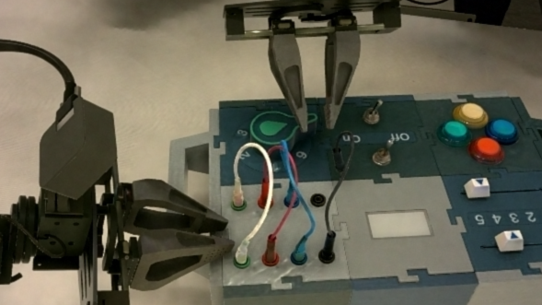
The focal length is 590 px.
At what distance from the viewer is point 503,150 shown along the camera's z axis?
1.848ft

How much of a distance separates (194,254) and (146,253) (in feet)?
0.142

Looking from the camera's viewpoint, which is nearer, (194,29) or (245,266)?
(245,266)

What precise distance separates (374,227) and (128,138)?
0.320 metres

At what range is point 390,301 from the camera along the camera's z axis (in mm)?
479

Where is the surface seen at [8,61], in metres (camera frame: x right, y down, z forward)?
(-0.342, -0.119, 0.774)

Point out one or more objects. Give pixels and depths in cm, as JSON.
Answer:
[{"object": "blue wire", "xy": [292, 181], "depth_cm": 41.9}, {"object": "white wire", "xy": [267, 207], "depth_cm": 42.4}]

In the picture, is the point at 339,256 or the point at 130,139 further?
the point at 130,139

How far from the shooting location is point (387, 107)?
1.972 feet

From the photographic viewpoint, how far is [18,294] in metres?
0.550

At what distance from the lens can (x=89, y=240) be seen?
409mm

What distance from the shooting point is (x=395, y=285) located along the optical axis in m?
0.465

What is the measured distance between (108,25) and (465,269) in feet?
1.929

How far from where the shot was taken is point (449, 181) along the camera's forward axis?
1.759 feet

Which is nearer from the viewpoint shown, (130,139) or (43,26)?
(130,139)

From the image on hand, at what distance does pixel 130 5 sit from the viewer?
33.99 inches

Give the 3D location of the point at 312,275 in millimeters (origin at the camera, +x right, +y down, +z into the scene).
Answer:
(33, 97, 469)

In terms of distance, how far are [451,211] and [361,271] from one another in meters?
0.103
